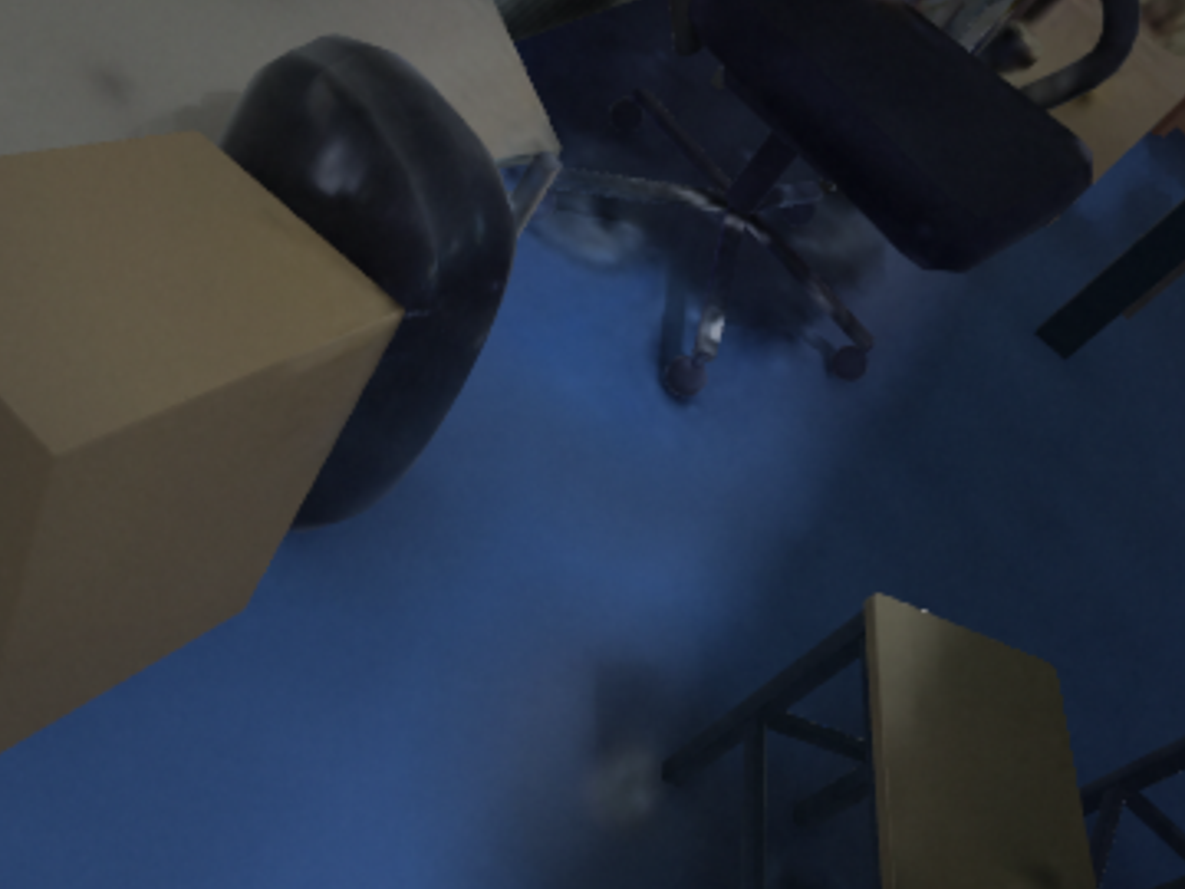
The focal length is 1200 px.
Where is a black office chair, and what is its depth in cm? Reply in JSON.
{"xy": [923, 176], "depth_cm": 152.4}
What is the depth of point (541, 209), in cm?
179.8
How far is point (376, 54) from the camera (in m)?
0.973
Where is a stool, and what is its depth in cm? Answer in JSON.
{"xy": [939, 818], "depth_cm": 98.5}
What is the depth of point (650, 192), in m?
1.822
